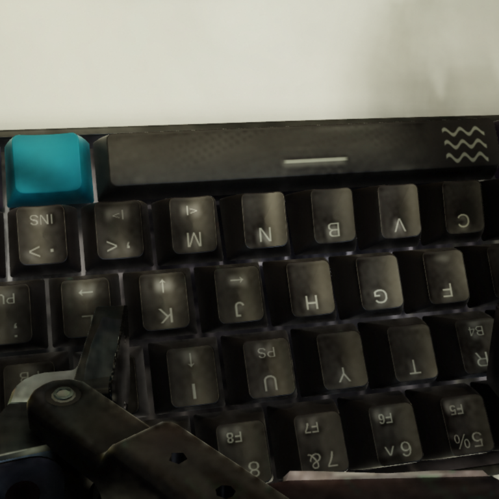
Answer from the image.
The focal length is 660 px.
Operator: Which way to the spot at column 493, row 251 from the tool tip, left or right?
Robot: Right.
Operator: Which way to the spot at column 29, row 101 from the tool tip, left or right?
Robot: Left.
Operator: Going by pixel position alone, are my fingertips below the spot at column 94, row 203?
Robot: Yes.
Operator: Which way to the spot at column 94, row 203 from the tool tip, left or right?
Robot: Left.
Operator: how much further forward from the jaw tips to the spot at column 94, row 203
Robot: 0.7 centimeters.
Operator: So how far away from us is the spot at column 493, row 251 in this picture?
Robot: 18.0 centimeters.
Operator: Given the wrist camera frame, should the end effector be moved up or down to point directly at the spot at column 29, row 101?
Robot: Up.
